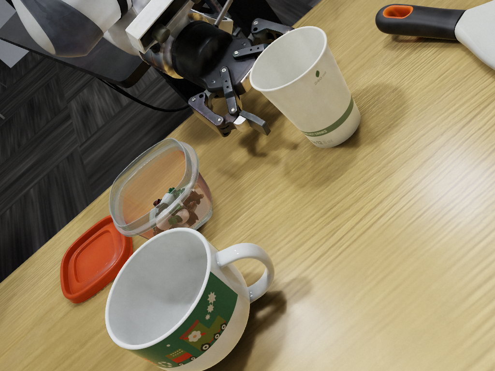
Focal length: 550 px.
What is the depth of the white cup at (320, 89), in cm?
59.2
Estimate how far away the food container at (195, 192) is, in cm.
63.9
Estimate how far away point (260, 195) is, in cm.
62.0
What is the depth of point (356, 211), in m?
0.53
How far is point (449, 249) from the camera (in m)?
0.45
